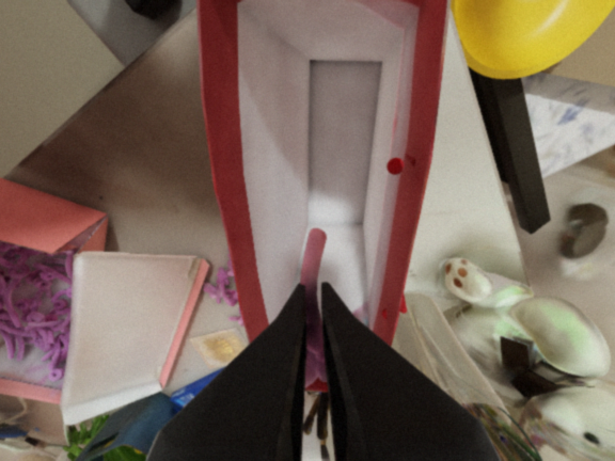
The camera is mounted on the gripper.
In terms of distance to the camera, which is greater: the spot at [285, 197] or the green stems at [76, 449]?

The green stems at [76, 449].

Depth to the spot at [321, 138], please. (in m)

0.30 m.

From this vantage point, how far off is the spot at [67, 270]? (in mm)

366 mm.

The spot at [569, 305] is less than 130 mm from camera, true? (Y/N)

N.

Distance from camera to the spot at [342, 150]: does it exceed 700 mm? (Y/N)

N.

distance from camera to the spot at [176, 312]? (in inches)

17 in.

